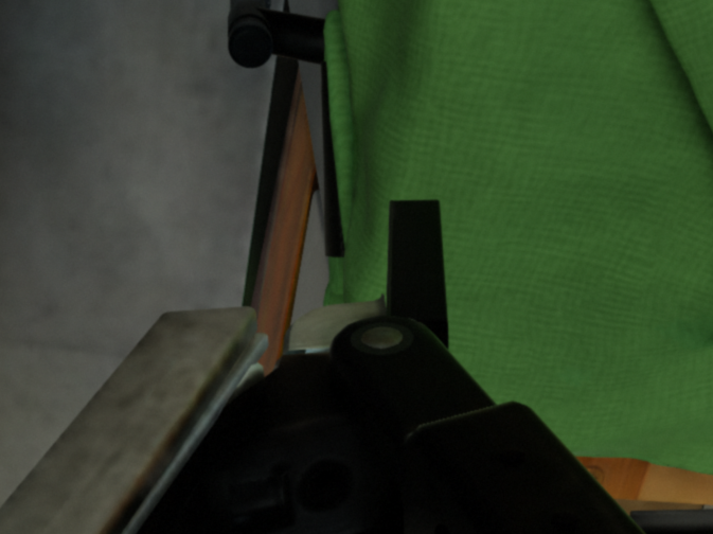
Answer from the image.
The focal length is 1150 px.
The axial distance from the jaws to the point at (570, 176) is 7.3 centimeters.
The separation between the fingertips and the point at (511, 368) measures 9.5 centimeters.
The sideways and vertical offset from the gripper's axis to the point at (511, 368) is 0.6 centimeters left and 6.5 centimeters down.
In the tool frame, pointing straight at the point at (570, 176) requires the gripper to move down.
